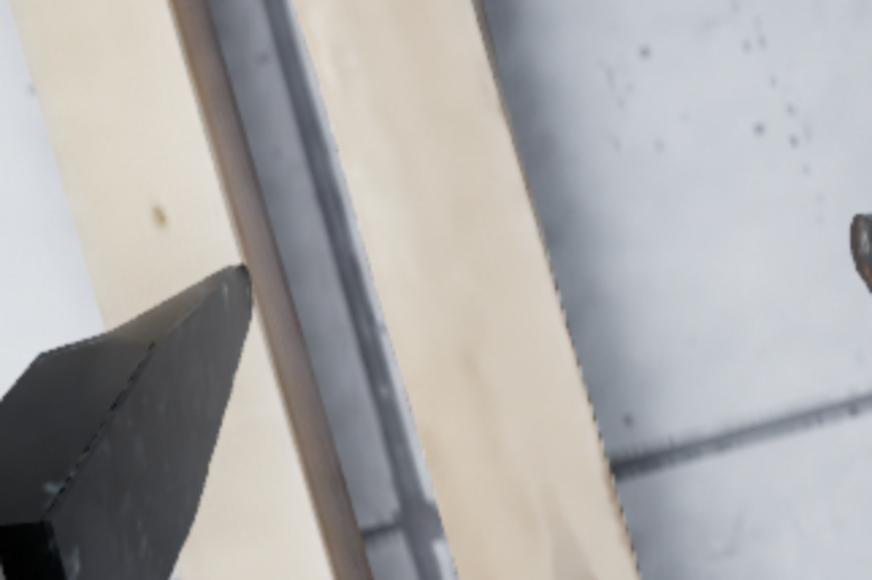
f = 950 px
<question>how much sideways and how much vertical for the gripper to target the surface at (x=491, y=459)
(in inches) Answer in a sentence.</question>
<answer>It needs 0.3 inches to the left and 2.1 inches down.</answer>
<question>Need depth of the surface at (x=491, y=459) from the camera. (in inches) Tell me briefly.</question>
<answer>6.8 inches or so.</answer>
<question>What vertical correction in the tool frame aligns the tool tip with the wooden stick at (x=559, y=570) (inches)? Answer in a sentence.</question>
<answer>You need 2.9 inches down.</answer>
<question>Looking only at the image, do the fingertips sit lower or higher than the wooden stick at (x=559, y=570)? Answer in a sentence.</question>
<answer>In the image, the fingertips appear higher than the wooden stick at (x=559, y=570).</answer>
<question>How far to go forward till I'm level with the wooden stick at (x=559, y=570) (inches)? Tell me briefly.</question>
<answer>Around 0.7 inches forward.</answer>
